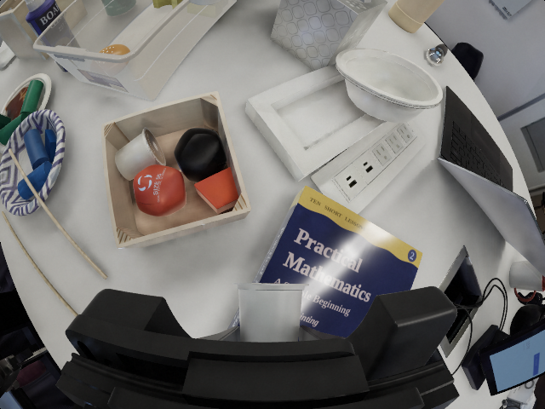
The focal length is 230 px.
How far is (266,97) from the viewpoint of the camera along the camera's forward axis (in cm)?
26.6

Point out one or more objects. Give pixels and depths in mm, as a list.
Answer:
- white tray (308, 107): 297 mm
- tablet (494, 347): 233 mm
- black laptop (459, 154): 351 mm
- white bowl (392, 82): 311 mm

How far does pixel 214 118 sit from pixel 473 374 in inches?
27.20

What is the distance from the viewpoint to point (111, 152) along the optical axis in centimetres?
20.1

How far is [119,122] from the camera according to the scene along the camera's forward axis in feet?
0.645

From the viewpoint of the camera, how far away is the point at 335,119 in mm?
303

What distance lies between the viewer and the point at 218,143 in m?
0.219

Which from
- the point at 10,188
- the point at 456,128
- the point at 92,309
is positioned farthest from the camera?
the point at 456,128

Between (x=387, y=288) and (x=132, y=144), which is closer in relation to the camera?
(x=132, y=144)

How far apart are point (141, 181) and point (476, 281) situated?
0.577 m

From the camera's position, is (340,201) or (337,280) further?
(340,201)

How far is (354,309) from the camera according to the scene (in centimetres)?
22.9

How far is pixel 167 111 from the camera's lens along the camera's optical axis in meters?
0.216

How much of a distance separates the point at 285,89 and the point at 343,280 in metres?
0.239

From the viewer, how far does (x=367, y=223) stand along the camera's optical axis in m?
0.249

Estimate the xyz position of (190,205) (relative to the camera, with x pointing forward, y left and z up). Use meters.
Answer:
(0.254, 0.093, -0.001)

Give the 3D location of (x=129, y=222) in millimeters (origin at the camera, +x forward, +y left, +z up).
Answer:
(215, 151, -19)

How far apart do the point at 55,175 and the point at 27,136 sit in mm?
103
